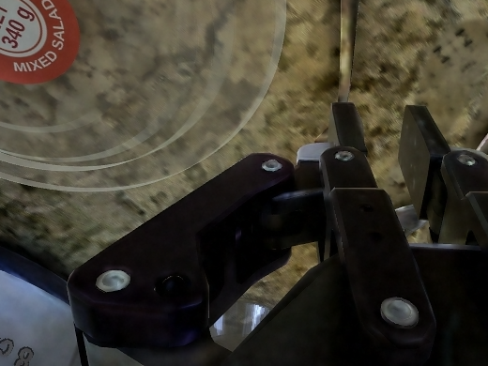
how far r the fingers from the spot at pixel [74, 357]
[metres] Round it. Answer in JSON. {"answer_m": 0.24}
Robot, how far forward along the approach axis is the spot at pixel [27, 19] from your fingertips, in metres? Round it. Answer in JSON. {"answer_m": 0.04}
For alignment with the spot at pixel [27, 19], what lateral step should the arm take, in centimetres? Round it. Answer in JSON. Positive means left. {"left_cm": 13}
